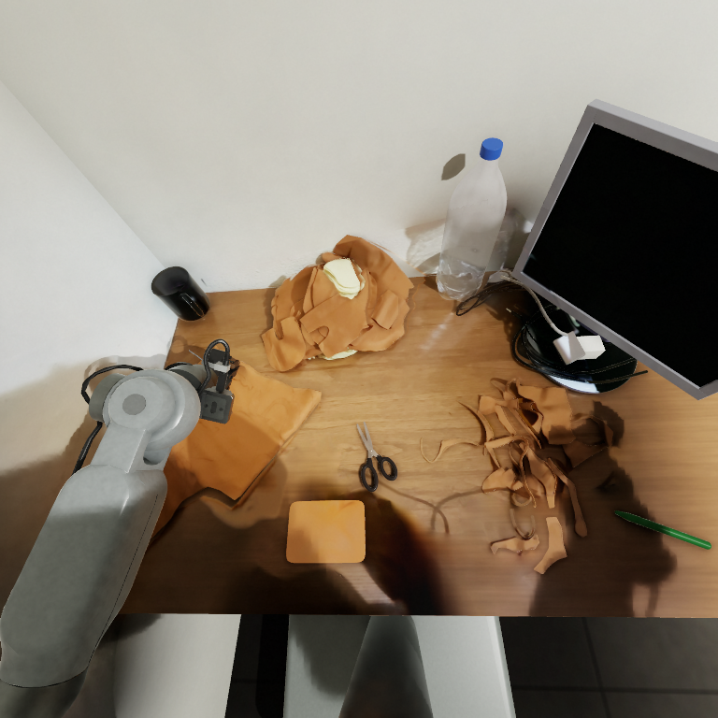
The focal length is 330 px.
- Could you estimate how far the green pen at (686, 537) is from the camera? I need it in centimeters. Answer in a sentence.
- I'd estimate 51 cm.
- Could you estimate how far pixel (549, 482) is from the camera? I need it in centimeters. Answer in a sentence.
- I'd estimate 56 cm.
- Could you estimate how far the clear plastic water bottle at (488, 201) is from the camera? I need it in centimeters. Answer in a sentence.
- I'd estimate 53 cm.
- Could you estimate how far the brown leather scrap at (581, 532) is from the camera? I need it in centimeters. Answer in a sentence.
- I'd estimate 53 cm.
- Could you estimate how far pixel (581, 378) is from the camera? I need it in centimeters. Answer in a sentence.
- I'd estimate 63 cm.
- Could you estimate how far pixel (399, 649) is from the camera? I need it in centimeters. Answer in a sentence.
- I'd estimate 57 cm.
